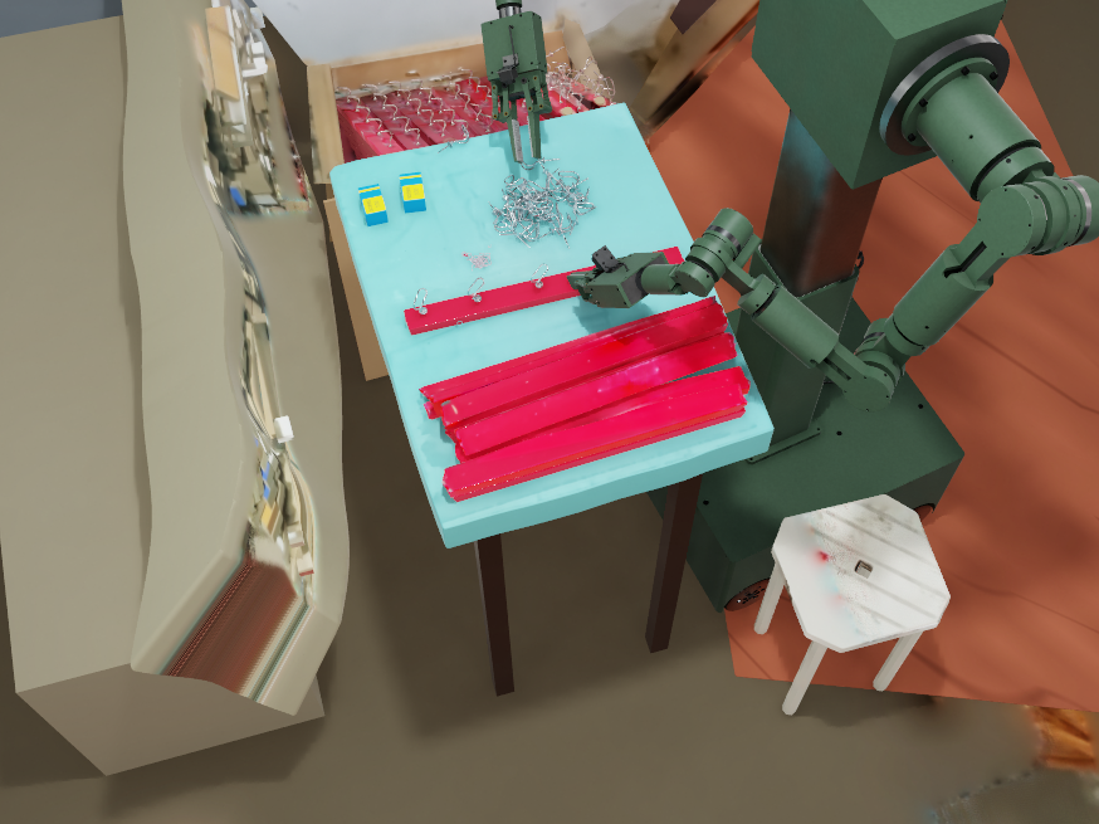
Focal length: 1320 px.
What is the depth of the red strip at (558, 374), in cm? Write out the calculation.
Physical size ~ 46.8 cm
Edges: (441, 417), (724, 315)
Apparent size = sqrt((724 - 441)**2 + (417 - 315)**2) = 301 px
Depth = focal length * physical size / apparent size = 1320 * 46.8 / 301 = 205.2 cm
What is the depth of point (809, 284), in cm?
229.0
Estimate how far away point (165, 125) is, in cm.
256.4
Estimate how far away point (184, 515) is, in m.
2.128
